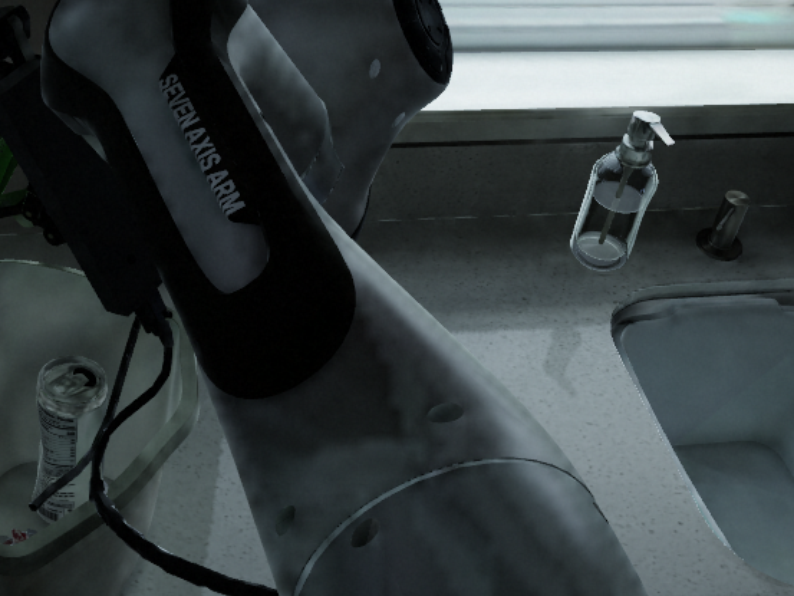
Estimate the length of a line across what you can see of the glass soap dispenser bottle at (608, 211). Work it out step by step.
Physical span ~ 6.3 cm
Edge pixels: (583, 203), (640, 221)
Apparent span = sqrt((640 - 583)**2 + (221 - 203)**2) = 60 px
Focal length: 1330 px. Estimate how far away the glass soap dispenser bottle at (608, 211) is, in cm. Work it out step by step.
Depth = focal length * physical span / apparent span = 1330 * 6.3 / 60 = 139.7 cm
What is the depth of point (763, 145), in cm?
153.7
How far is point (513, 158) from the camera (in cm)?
147.8
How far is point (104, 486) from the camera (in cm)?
70.1
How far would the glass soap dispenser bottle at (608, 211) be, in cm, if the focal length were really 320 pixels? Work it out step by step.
Depth = focal length * physical span / apparent span = 320 * 6.3 / 60 = 33.6 cm
